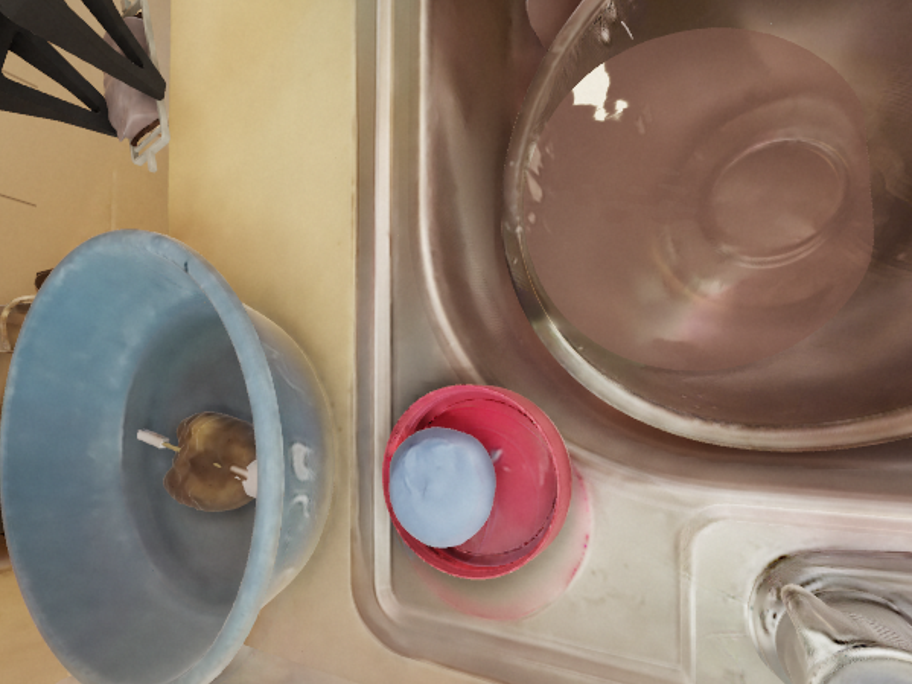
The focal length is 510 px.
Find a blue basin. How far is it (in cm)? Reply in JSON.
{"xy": [125, 364], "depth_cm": 34.3}
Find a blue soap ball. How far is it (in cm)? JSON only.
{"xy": [433, 508], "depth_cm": 22.5}
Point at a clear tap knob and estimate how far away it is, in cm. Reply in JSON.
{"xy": [874, 663], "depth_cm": 12.3}
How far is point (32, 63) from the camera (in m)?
0.29
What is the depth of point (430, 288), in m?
0.26
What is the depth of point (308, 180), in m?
0.30
